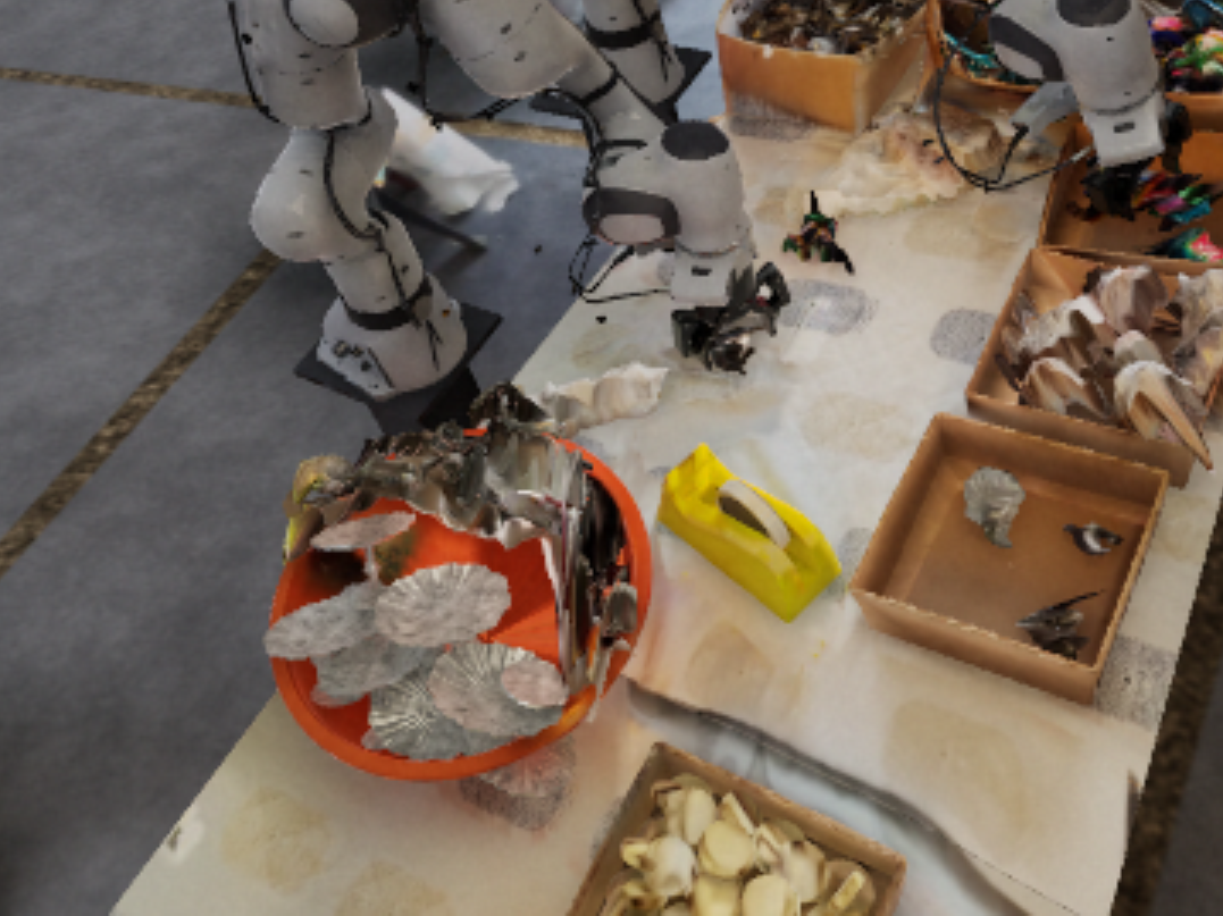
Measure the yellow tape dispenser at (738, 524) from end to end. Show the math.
Physical size ≈ 20.3 cm
Opposite edges: (671, 470), (823, 592)
Apparent size = √((823 - 671)² + (592 - 470)²) = 195 px
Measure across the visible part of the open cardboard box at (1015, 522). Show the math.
Physical size ≈ 25.3 cm
Opposite edges: (964, 663), (1045, 440)
Apparent size = √((1045 - 964)² + (663 - 440)²) = 237 px
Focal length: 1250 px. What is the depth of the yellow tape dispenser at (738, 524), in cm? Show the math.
Depth = focal length × physical size / apparent size = 1250 × 20.3 / 195 = 130.1 cm
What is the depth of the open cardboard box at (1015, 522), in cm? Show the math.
Depth = focal length × physical size / apparent size = 1250 × 25.3 / 237 = 133.4 cm
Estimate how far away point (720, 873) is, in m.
1.100
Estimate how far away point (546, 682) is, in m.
1.196
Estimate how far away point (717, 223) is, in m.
1.357
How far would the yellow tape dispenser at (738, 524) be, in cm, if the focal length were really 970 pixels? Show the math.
Depth = focal length × physical size / apparent size = 970 × 20.3 / 195 = 101.0 cm
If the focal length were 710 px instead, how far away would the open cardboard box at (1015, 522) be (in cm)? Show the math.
Depth = focal length × physical size / apparent size = 710 × 25.3 / 237 = 75.8 cm
